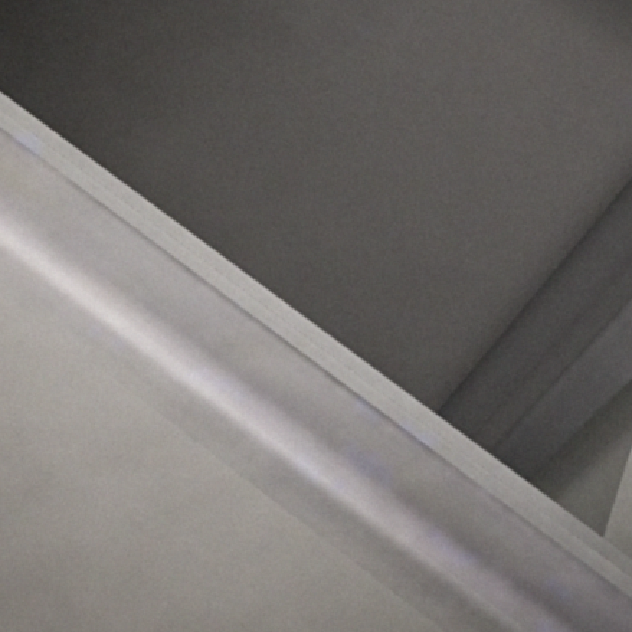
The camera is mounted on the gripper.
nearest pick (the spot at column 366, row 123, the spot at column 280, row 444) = the spot at column 280, row 444
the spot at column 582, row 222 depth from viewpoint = 35.1 centimetres
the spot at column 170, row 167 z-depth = 40.6 centimetres
